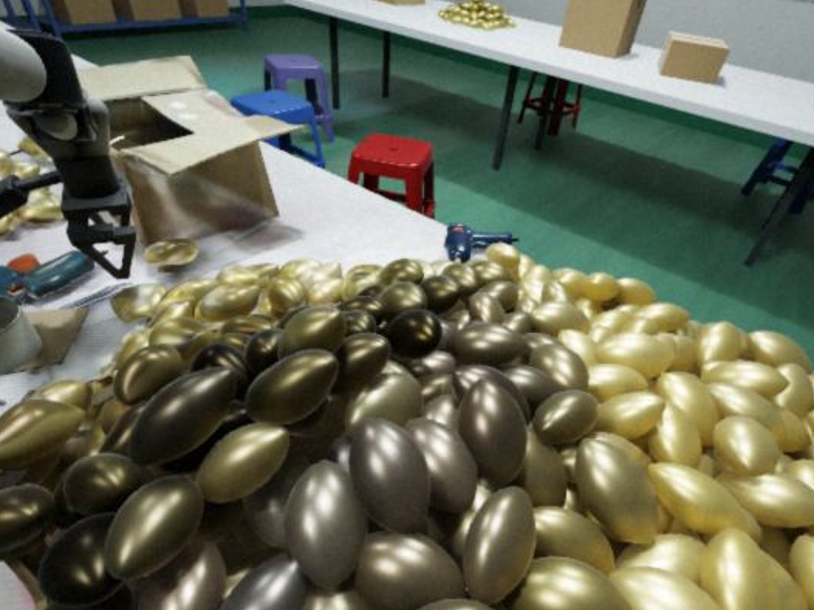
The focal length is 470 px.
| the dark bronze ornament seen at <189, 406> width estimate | 4.3 cm |
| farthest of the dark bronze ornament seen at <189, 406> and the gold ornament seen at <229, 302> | The gold ornament |
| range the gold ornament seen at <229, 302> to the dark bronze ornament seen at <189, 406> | 25.4 cm |
